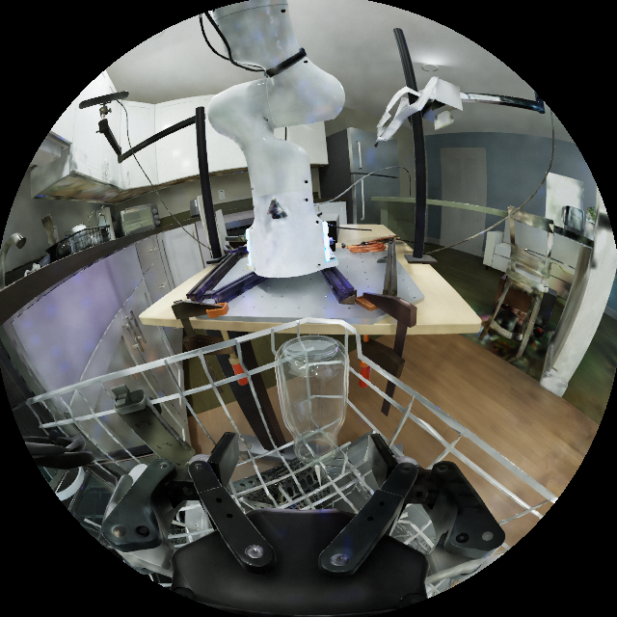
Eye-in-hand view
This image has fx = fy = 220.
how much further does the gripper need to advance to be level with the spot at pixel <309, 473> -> roughly 222 millimetres
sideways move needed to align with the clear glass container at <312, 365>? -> right 7 millimetres
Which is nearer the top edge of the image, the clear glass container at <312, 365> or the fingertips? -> the clear glass container at <312, 365>
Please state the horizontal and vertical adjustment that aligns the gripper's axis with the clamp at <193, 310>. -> left 194 millimetres and up 93 millimetres
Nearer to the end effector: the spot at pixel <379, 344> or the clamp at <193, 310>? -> the spot at pixel <379, 344>
